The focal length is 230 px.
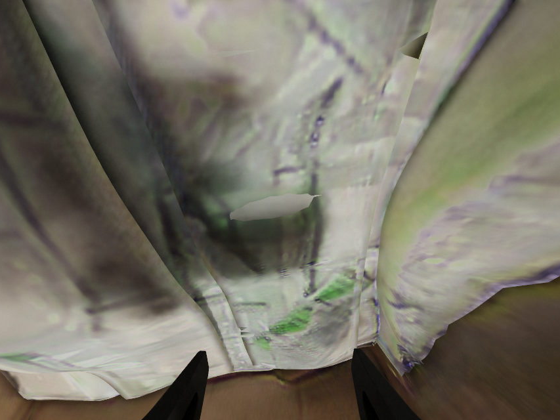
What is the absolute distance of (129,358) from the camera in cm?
19.5

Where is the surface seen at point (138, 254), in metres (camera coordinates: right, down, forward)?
(-0.072, 0.023, 0.119)

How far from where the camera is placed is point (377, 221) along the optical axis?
17.4 cm

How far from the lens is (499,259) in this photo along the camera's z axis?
0.379 ft

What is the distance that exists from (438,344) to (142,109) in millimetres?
252

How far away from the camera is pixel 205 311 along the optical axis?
203 millimetres

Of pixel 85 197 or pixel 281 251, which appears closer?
pixel 85 197

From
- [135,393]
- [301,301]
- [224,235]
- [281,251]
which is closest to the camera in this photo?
[224,235]

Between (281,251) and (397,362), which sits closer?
(281,251)

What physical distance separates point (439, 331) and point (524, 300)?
7.3 cm

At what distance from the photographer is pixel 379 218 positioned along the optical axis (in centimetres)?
17.3

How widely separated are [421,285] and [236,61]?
0.175 meters

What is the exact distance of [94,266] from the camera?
11.3cm

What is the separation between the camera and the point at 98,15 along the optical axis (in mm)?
76

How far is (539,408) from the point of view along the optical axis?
12.5 centimetres

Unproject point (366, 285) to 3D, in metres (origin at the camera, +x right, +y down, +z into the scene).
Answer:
(0.080, 0.070, 0.217)

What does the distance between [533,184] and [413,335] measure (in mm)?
159

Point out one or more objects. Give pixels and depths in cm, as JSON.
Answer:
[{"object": "white plastic packaging", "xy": [230, 125], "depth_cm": 10.8}]
